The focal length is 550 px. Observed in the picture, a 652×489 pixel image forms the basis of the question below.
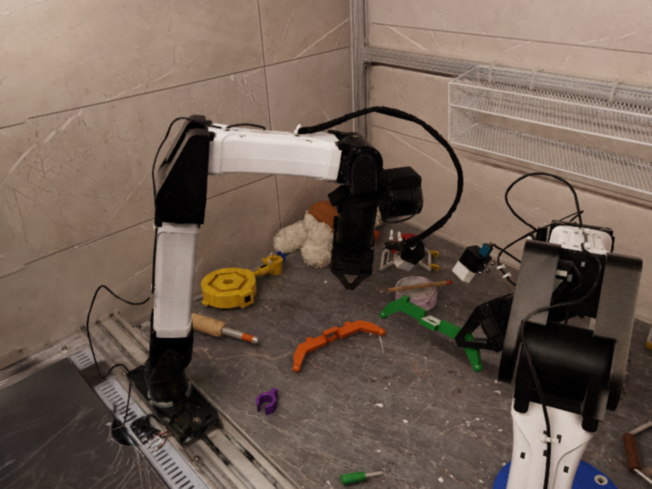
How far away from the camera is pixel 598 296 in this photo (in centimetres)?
47.2

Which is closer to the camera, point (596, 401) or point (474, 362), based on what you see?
point (596, 401)

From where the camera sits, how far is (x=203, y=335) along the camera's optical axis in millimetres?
1084

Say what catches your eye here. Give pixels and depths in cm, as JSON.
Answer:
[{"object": "orange plastic toy", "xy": [305, 346], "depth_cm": 100.8}, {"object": "white wire basket", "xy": [637, 114], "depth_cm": 83.7}, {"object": "yellow toy", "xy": [233, 288], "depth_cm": 115.3}, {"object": "green bent toy", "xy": [403, 302], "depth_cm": 89.1}]

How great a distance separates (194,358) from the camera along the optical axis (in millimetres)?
1026

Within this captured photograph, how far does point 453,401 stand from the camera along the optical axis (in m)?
0.899

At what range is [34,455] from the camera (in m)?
0.845

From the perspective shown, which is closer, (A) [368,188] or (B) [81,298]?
(A) [368,188]

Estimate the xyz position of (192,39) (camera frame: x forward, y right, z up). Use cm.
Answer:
(107.0, -26.2, 40.1)

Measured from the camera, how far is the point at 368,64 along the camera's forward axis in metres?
1.362

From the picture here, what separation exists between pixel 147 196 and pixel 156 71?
0.248 meters

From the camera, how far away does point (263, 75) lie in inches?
47.68

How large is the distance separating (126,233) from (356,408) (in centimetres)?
58.6

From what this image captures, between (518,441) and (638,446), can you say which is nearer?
(518,441)

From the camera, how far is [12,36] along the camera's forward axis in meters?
0.859

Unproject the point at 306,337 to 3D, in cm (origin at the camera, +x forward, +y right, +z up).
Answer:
(106.1, -3.7, -18.0)

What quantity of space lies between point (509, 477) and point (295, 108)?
3.332ft

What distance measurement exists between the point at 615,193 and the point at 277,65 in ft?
2.463
